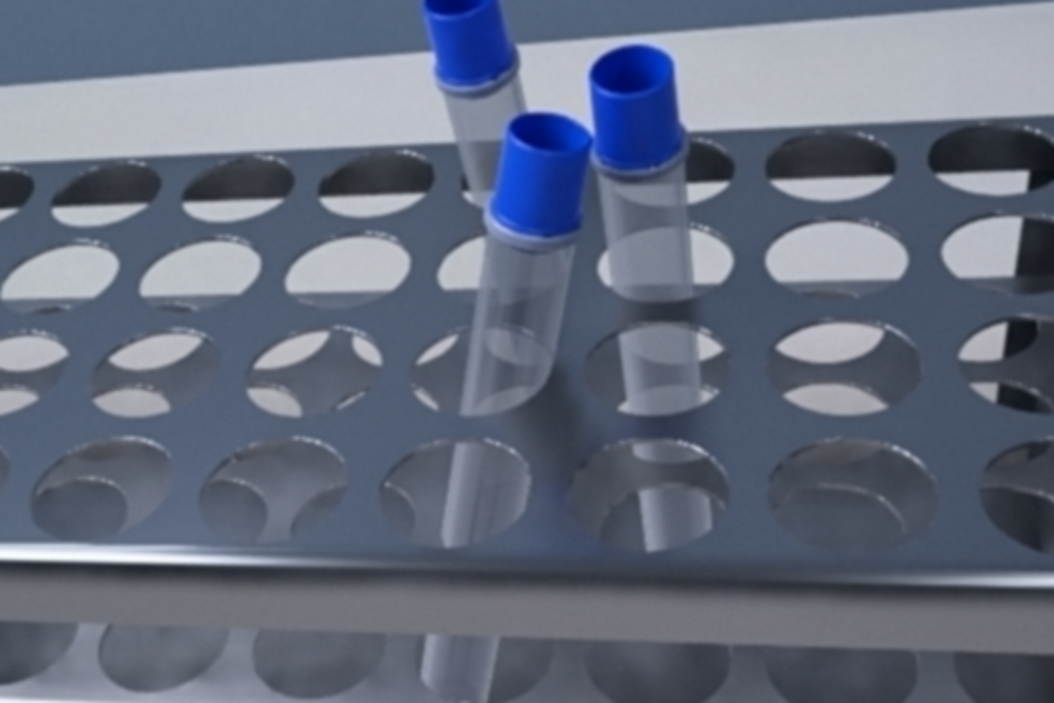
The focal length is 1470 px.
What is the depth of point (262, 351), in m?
0.232
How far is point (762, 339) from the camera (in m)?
0.215
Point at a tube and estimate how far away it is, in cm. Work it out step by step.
Pixel: (660, 234)
Opposite edges: (602, 214), (689, 211)
Size in the image = √((689 − 602)² + (214 − 211)²) = 87 px
Real size ≈ 1.3 cm
Depth = focal length × real size ÷ size in the image = 1470 × 1.3 ÷ 87 = 22.0 cm
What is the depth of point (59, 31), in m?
0.844
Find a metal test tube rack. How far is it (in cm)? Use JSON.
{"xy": [21, 657], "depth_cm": 30.4}
